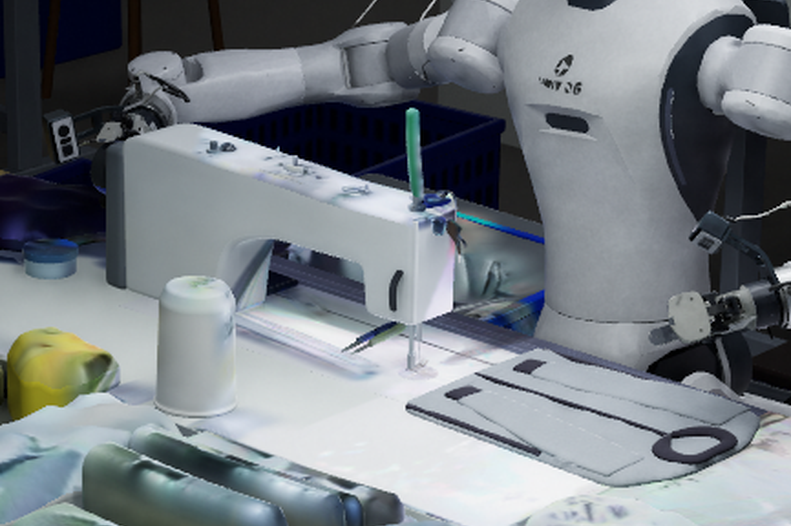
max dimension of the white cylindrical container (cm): 17
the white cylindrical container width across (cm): 9
